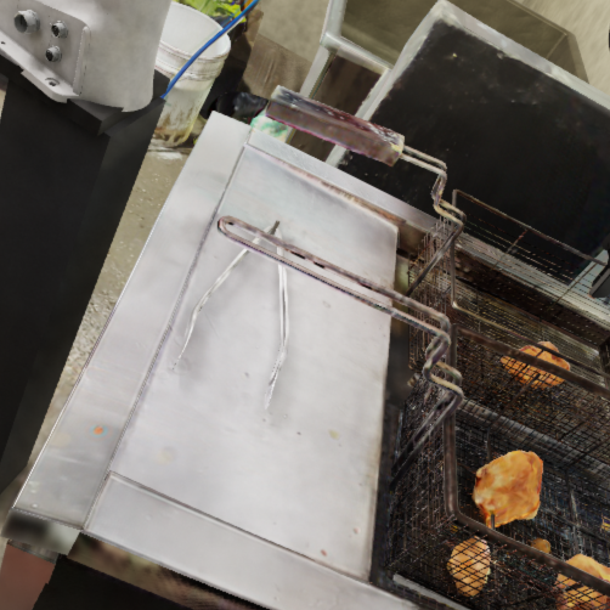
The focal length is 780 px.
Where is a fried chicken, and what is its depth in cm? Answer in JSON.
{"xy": [513, 475], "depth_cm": 77.9}
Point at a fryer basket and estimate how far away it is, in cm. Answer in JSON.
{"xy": [300, 111], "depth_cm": 82.5}
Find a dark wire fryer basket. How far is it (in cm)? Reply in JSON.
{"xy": [602, 586], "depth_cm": 63.1}
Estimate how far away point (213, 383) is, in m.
0.729
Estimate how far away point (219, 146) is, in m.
0.996
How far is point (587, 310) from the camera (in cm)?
109.3
